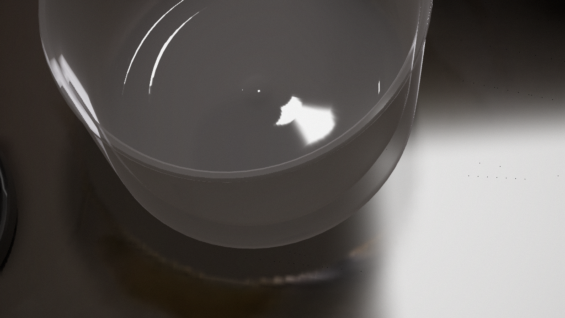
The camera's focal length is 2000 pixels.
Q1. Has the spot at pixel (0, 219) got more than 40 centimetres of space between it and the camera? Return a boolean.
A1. true

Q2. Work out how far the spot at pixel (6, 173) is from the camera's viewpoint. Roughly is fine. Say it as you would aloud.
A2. fifty-seven centimetres

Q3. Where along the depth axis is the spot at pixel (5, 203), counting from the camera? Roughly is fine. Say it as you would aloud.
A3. fifty-seven centimetres

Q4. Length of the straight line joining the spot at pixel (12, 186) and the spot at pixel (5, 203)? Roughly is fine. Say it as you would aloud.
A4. one centimetre

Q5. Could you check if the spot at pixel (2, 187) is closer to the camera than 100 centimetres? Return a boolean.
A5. true

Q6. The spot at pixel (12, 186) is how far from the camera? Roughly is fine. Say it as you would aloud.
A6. fifty-eight centimetres

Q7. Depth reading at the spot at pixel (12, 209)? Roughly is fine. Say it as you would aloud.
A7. fifty-seven centimetres

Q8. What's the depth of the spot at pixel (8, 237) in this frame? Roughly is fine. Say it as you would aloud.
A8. fifty-seven centimetres

